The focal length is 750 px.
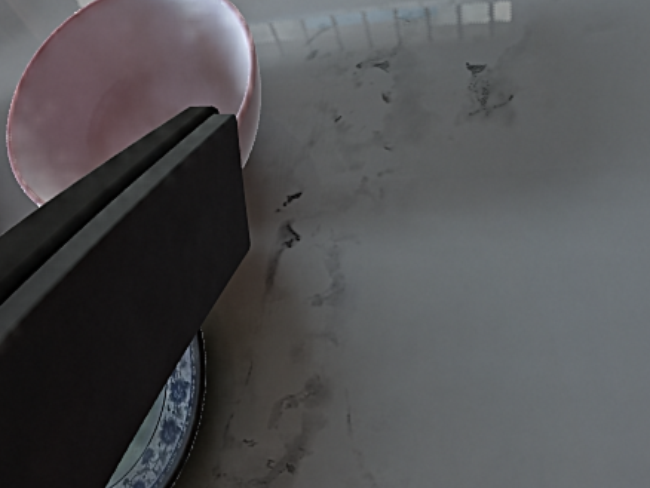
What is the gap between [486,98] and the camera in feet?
1.420

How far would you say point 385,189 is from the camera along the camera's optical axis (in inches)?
16.76

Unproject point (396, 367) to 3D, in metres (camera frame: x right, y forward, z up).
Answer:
(0.037, 0.389, -0.065)

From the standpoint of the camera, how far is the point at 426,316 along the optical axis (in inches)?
15.53

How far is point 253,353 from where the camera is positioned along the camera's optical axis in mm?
408

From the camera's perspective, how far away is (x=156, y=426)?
394 mm

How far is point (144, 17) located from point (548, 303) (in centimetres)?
29.0

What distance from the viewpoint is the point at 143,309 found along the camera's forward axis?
74 millimetres

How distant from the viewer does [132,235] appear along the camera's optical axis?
0.071 metres

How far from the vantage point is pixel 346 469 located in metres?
0.376

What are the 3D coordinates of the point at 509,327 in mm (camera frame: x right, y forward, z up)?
(96, 383, -44)

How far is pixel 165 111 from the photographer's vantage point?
464 mm

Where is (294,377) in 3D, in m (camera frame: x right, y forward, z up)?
(-0.017, 0.399, -0.071)

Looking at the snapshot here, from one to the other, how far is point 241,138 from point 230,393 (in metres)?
0.137
